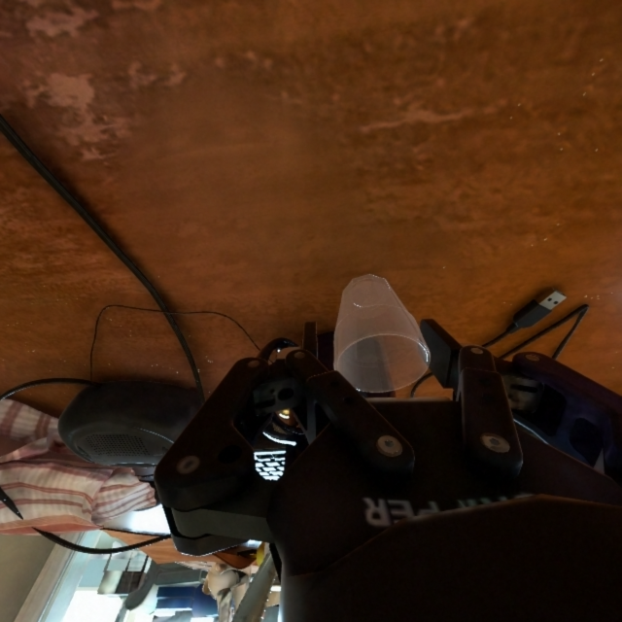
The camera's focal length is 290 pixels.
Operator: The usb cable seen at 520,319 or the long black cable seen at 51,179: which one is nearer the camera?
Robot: the long black cable
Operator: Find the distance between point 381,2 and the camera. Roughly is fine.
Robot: 11 cm
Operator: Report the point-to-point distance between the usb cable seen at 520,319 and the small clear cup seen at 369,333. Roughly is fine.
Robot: 14 cm
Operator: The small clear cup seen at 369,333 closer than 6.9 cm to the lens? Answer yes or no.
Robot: no
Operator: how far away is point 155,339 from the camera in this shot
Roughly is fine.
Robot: 24 cm
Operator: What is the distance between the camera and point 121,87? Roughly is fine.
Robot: 13 cm
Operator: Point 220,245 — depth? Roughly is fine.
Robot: 18 cm
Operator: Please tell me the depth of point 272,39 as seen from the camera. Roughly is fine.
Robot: 12 cm
